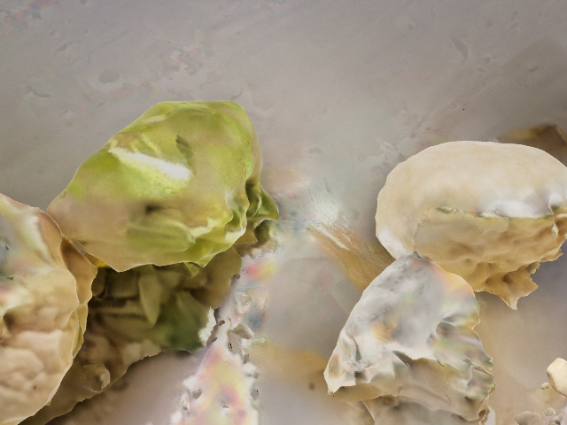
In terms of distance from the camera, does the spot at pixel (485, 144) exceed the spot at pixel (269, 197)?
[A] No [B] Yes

A

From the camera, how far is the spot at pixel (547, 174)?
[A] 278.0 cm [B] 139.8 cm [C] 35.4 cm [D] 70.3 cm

C

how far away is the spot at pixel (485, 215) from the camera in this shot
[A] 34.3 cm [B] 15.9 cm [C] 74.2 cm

A

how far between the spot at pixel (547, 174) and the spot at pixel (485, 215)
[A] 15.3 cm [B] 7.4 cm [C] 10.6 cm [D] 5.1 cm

D

